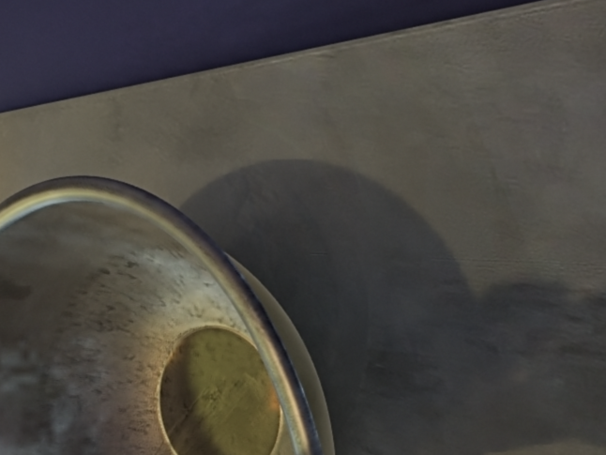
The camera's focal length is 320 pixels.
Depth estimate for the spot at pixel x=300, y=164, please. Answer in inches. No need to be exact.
7 inches
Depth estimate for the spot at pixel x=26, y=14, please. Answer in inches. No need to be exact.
8 inches
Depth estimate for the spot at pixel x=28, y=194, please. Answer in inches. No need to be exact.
5 inches
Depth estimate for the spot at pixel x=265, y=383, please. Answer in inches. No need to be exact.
6 inches
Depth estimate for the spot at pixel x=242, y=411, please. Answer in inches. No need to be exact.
6 inches
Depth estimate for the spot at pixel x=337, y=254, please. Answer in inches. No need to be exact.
6 inches
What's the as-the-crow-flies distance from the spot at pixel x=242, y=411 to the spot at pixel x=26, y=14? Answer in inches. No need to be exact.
9 inches
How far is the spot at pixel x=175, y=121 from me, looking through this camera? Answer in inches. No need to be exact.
8 inches
